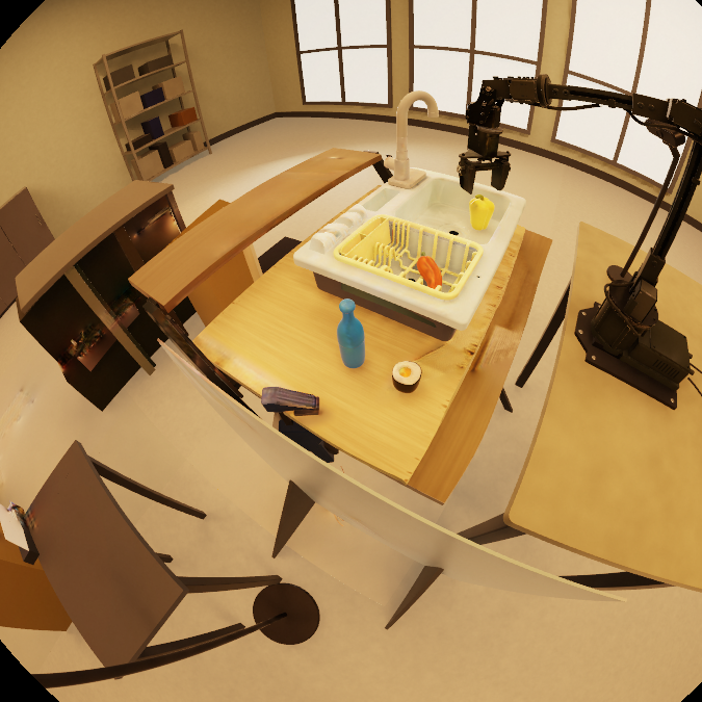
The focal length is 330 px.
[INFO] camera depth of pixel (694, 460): 11.2 inches
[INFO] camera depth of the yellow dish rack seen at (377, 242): 18.2 inches
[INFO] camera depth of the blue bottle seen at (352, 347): 15.2 inches
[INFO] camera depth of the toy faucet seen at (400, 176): 21.7 inches
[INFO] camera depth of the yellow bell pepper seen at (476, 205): 20.0 inches
